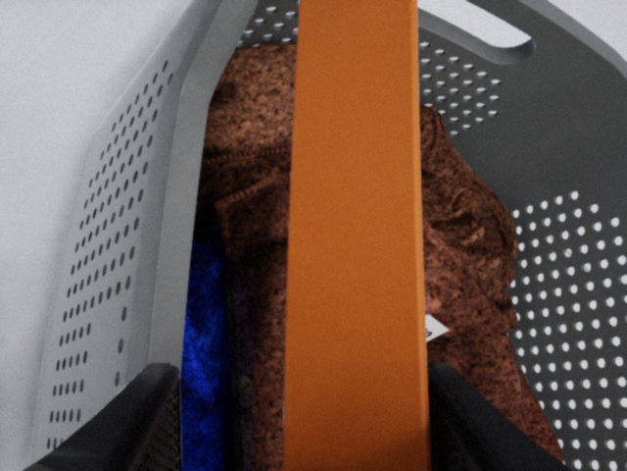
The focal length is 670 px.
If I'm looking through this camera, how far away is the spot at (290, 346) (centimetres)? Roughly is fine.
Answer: It's about 12 centimetres away.
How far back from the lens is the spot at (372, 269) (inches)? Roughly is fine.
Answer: Somewhere near 5 inches.
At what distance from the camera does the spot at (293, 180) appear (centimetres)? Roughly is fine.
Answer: Looks like 13 centimetres.
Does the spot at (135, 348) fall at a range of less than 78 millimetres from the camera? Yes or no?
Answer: no
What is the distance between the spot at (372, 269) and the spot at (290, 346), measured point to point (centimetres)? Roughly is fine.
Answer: roughly 2 centimetres
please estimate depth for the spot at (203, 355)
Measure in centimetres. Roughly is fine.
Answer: Approximately 29 centimetres.
